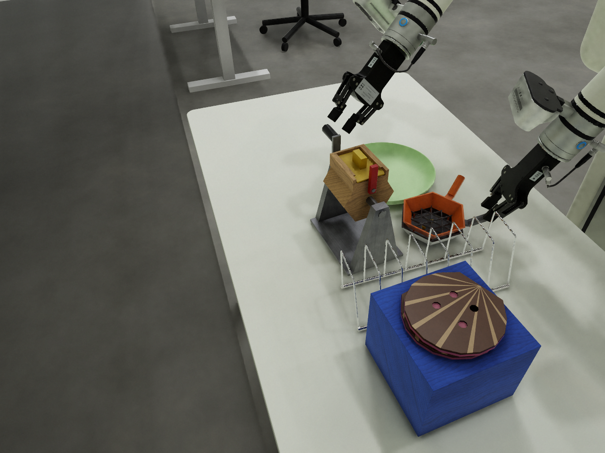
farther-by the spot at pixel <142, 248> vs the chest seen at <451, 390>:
1.35 metres
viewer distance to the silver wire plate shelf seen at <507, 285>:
0.72 metres
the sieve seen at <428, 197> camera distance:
0.84 metres
